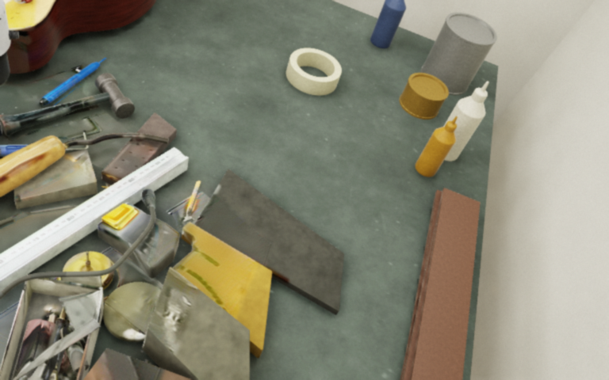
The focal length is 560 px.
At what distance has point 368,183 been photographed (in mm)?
947

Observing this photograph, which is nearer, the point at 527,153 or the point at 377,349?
the point at 377,349

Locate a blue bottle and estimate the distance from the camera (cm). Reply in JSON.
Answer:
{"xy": [387, 35], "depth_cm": 120.7}

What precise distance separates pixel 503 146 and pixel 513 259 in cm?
40.8

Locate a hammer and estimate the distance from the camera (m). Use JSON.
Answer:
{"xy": [23, 122], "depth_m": 0.823}

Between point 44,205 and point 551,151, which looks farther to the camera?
point 551,151

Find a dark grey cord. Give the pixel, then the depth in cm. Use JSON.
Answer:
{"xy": [148, 199], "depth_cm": 76.2}

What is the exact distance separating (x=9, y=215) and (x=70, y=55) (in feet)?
1.174

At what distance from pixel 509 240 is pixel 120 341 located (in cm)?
75.8

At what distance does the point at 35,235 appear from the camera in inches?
27.64

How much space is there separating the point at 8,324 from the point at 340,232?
463 millimetres

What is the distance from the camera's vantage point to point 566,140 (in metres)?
1.045

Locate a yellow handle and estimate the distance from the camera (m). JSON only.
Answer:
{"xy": [44, 151], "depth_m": 0.743}

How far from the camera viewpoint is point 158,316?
628 millimetres

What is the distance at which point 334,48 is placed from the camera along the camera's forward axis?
1189 millimetres

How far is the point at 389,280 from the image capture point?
0.824 m

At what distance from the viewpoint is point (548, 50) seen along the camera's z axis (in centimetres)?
132.5

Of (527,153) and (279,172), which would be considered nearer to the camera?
(279,172)

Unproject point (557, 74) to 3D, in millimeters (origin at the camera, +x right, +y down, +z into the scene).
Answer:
(561, -257, 1232)

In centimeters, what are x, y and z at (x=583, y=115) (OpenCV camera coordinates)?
(51.4, -13.8, 102.5)

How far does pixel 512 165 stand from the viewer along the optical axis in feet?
4.094
